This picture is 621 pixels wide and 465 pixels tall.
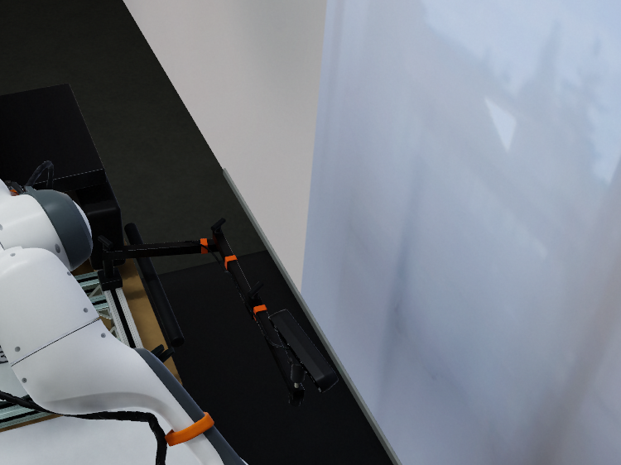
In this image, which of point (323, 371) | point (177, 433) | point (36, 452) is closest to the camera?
point (177, 433)

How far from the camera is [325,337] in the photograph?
104.25 inches

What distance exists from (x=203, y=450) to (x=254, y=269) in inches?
79.42

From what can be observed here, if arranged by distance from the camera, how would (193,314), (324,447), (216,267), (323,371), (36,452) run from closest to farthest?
(323,371)
(36,452)
(324,447)
(193,314)
(216,267)

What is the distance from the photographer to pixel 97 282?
66.97 inches

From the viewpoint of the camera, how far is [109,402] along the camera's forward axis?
2.886 ft

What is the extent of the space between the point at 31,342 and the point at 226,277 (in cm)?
202.1

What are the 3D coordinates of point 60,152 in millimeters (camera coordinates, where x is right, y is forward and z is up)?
(-512, 1662, 164)

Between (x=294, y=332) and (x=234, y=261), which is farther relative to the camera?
(x=234, y=261)

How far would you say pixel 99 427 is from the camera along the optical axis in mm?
1465

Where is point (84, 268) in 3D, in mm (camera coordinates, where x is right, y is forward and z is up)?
(-501, 1787, -80)

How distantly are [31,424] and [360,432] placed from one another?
1176 millimetres

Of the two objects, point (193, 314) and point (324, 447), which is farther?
point (193, 314)

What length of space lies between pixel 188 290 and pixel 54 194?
1.842 metres

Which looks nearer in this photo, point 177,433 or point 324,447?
point 177,433

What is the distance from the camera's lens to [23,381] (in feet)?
2.847

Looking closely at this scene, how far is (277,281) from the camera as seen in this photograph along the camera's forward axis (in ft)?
9.438

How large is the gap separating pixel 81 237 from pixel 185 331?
171.7cm

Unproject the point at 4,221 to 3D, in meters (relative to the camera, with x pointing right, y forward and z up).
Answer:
(-0.360, 0.947, 0.013)

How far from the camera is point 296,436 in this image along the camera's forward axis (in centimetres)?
237.4

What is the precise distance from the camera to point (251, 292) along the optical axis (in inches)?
58.04

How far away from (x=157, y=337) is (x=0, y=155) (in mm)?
493

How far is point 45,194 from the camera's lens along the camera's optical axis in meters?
0.987
